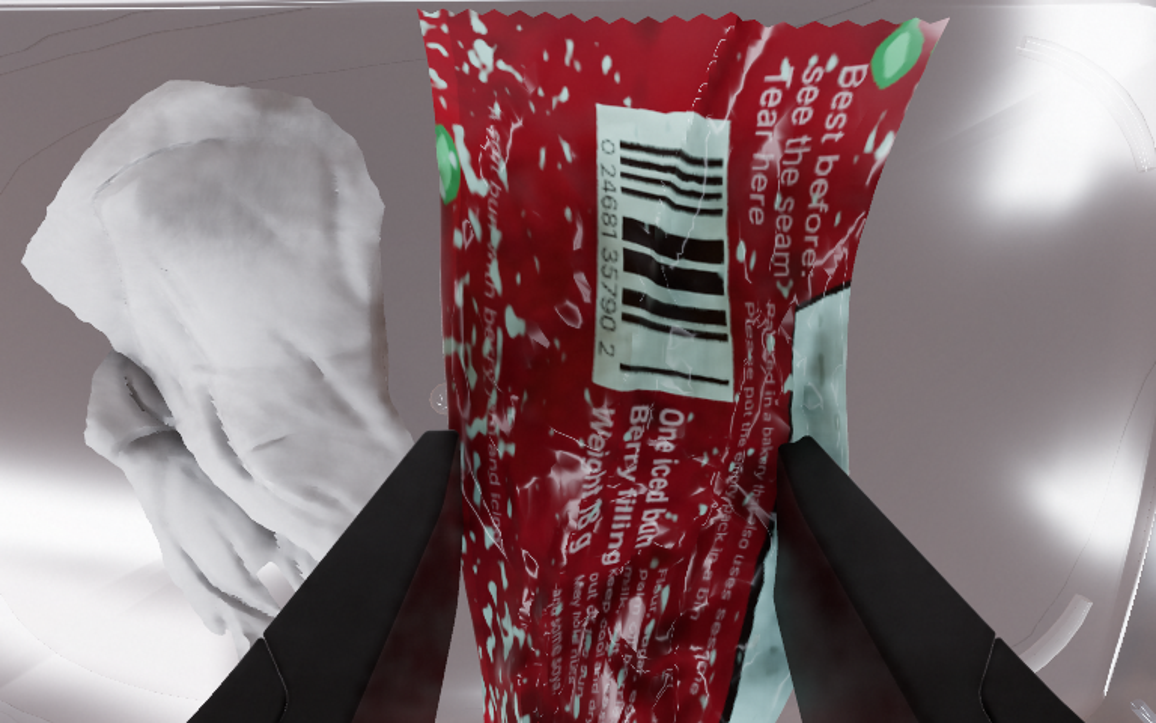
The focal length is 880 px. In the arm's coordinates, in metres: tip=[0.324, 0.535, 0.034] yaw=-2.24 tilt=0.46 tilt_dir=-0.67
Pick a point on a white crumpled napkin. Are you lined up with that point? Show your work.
White crumpled napkin: pixel (181, 201)
Where the gripper would land: (594, 349)
Error right in the image: about -0.059 m
Error up in the image: about 0.030 m
Image right, in the arm's axes = (cos(yaw), sin(yaw)) = (cos(-2.24), sin(-2.24)) = (-0.620, -0.784)
Image up, in the arm's axes = (-sin(yaw), cos(yaw)) = (0.784, -0.620)
Move = error right * image right + error up * image up = -0.059 * (-0.620, -0.784) + 0.030 * (0.784, -0.620) = (0.060, 0.028) m
New position = tip + move = (0.324, 0.535) + (0.060, 0.028) = (0.384, 0.563) m
Length of the move = sqrt(0.060^2 + 0.028^2) = 0.066 m
Lined up (within 0.02 m)? 0.066 >= 0.02, so no
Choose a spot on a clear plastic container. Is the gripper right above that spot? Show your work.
Clear plastic container: pixel (45, 24)
Where the gripper would land: (594, 349)
Error right in the image: about -0.101 m
Error up in the image: about 0.059 m
Image right, in the arm's axes = (cos(yaw), sin(yaw)) = (cos(-2.24), sin(-2.24)) = (-0.620, -0.784)
Image up, in the arm's axes = (-sin(yaw), cos(yaw)) = (0.784, -0.620)
Move = error right * image right + error up * image up = -0.101 * (-0.620, -0.784) + 0.059 * (0.784, -0.620) = (0.109, 0.043) m
New position = tip + move = (0.324, 0.535) + (0.109, 0.043) = (0.433, 0.578) m
Length of the move = sqrt(0.109^2 + 0.043^2) = 0.117 m
Lined up (within 0.02 m)? 0.117 >= 0.02, so no
